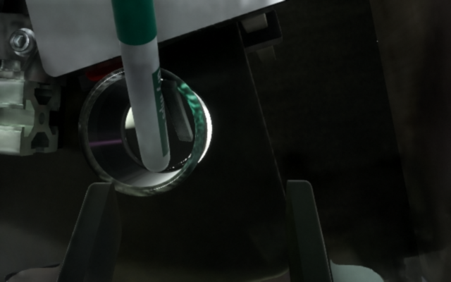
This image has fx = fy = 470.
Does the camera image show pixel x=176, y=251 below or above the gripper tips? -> below
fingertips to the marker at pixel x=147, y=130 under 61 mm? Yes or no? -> no
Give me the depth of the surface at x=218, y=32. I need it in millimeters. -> 274 mm
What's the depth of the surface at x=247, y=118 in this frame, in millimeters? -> 274 mm
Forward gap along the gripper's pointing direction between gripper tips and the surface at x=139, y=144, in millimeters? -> 98 mm
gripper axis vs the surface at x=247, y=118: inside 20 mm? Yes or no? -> no
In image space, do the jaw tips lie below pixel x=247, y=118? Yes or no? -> yes
